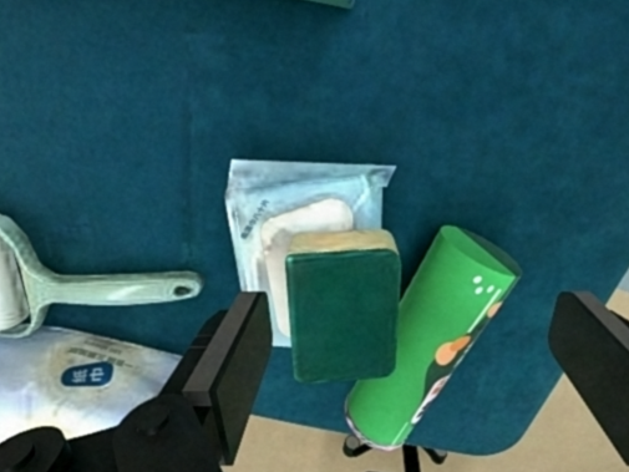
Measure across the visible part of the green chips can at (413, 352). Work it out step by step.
Actual span ≈ 20.1 cm
Edge pixels: (361, 432), (488, 241)
Span in the image = sqrt((488 - 361)^2 + (432 - 241)^2) = 229 px
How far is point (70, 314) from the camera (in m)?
0.342
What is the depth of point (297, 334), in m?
0.242
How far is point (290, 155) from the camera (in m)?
0.283
